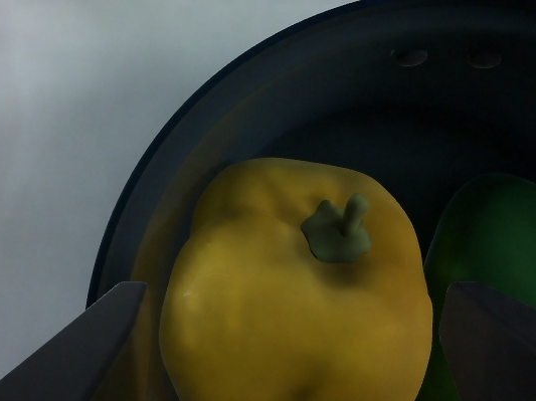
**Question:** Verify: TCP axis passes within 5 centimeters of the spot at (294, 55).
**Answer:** Yes.

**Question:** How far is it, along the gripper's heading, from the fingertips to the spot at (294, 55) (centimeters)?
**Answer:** 6.6

